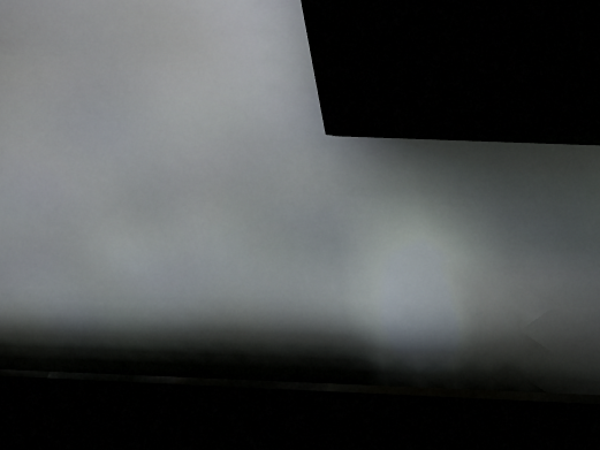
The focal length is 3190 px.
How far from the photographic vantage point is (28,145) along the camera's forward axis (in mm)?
3986

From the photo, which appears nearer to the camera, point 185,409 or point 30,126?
point 30,126

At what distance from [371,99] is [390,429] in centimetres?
60.9

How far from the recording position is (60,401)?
14.171ft

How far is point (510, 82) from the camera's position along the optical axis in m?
3.73

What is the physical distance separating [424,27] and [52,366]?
85.7 centimetres

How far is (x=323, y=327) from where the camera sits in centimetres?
411.7

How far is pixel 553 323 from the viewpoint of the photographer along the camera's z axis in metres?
4.03

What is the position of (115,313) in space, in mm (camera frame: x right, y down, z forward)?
(-241, 116, 4174)

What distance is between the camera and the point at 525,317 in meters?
4.03

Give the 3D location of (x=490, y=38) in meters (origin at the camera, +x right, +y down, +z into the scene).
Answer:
(0.219, -0.215, 3.687)

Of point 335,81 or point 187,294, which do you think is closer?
point 335,81

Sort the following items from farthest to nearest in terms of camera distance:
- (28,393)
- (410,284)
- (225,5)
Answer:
(28,393), (410,284), (225,5)

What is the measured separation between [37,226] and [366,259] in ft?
1.40

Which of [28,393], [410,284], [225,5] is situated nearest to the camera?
[225,5]

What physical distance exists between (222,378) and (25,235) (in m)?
0.34

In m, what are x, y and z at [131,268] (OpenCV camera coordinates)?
(-0.216, 0.056, 4.108)

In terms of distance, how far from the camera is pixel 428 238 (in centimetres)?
396.6

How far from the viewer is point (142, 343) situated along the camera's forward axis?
420.6 centimetres

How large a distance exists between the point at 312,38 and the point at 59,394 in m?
0.78

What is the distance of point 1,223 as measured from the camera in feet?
13.44

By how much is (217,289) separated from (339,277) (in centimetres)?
16.7

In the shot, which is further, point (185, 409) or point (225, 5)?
point (185, 409)
